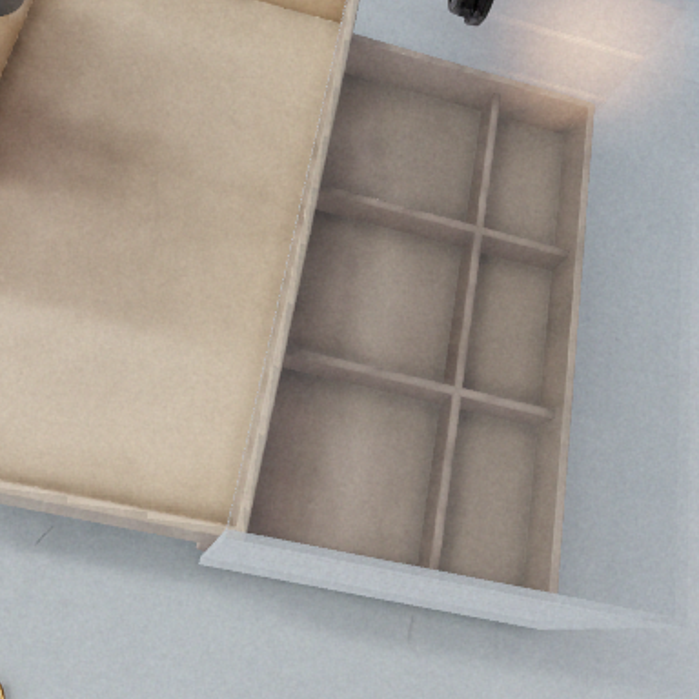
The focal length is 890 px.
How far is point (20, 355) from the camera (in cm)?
30.1
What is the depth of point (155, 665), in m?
0.315
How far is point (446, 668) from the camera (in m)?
0.337
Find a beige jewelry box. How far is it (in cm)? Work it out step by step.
Pixel: (556, 139)
Edge pixels: (293, 236), (689, 335)
Size in pixels = √((689 − 293)² + (335 − 236)²) = 408 px
Physical size ≈ 13.5 cm
Distance from the camera = focal length × physical size / size in pixels = 890 × 13.5 / 408 = 29.4 cm
